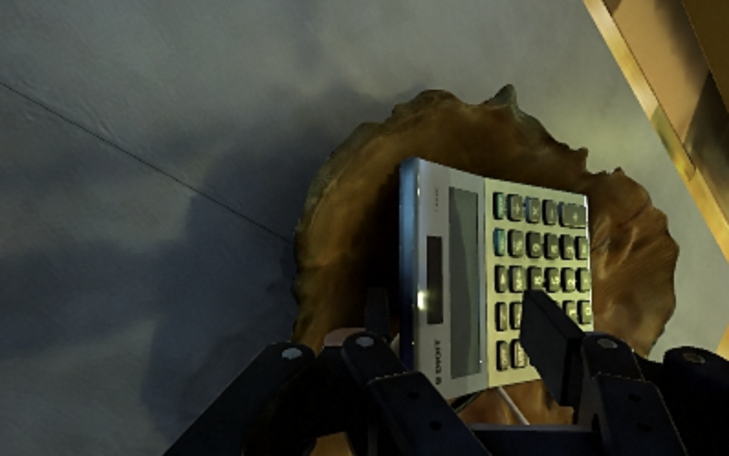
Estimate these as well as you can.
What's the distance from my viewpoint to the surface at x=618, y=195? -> From the viewpoint of this photo, the surface at x=618, y=195 is 27.6 cm away.
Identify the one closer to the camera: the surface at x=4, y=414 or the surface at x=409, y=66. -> Between the surface at x=4, y=414 and the surface at x=409, y=66, the lens is nearest to the surface at x=4, y=414.
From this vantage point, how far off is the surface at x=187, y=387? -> In this image, the depth of the surface at x=187, y=387 is roughly 20.1 cm.
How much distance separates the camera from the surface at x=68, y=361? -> The camera sees the surface at x=68, y=361 at a depth of 17.3 cm.
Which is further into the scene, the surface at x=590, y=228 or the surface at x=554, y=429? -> Of the surface at x=590, y=228 and the surface at x=554, y=429, the one farther from the camera is the surface at x=590, y=228.
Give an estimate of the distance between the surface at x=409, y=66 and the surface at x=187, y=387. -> The vector from the surface at x=409, y=66 to the surface at x=187, y=387 has a length of 18.0 cm.
